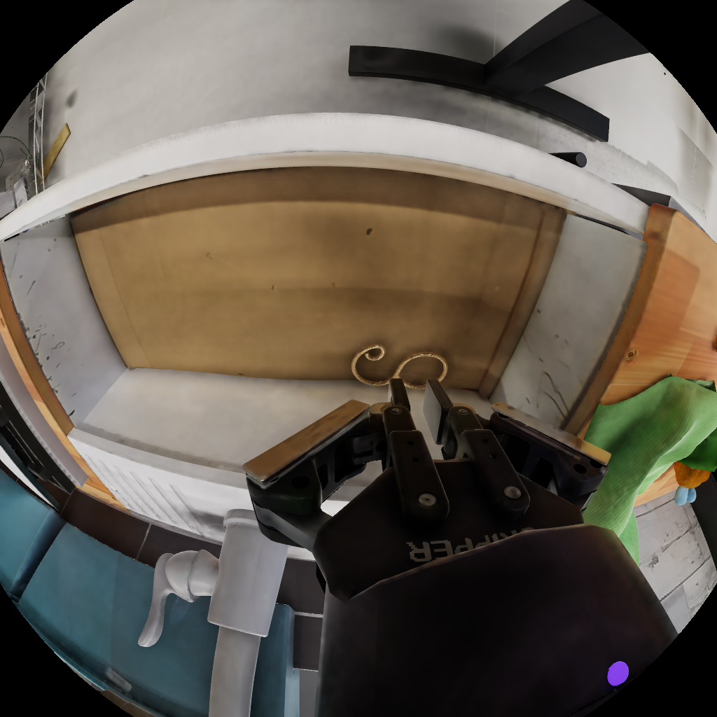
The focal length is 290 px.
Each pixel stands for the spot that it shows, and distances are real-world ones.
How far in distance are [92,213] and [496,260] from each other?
0.267 metres

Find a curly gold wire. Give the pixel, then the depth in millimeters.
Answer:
[400, 365], 207 millimeters

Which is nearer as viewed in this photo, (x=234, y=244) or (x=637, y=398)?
(x=637, y=398)

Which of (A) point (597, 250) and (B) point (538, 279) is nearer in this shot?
(A) point (597, 250)

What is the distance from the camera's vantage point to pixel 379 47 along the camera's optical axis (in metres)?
0.327

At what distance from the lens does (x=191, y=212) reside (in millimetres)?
134

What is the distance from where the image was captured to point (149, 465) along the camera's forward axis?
0.139m

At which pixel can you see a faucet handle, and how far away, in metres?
[167, 582], 0.112 metres

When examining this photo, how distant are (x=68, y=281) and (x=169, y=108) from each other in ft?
2.093

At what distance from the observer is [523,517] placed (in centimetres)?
6.5

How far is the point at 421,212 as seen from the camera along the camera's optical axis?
0.136 m

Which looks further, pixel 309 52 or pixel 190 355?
pixel 309 52

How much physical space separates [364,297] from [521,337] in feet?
0.349

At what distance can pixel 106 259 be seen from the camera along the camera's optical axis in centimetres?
14.7

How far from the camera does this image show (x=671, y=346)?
78 millimetres

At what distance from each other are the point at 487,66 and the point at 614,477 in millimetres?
662

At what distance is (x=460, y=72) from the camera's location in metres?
0.346

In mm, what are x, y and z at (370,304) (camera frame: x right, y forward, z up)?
(7, 180, 34)

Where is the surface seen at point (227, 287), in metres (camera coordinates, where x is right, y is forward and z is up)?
(-0.083, 0.168, 0.045)
